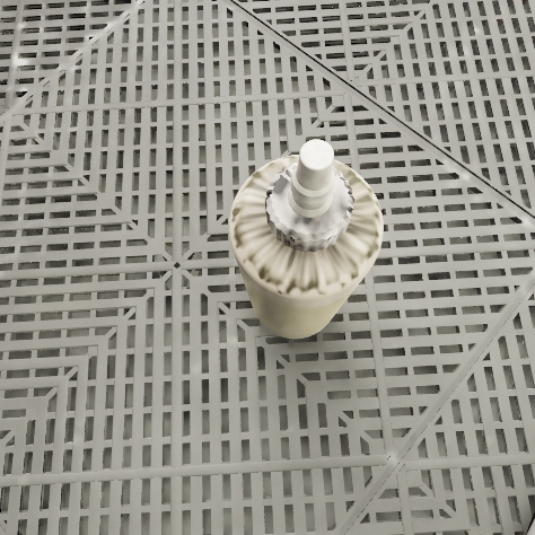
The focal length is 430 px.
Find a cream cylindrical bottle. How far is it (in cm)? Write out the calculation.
Position in the image: (286, 295)
Edge pixels: (237, 193), (356, 285)
Apparent span = sqrt((356 - 237)^2 + (285 - 193)^2) = 150 px
True span: about 5.8 cm
Depth = focal length * true span / apparent span = 430 * 5.8 / 150 = 16.6 cm
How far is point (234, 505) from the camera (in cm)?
27.7
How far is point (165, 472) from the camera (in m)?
0.282
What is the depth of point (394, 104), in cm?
35.4
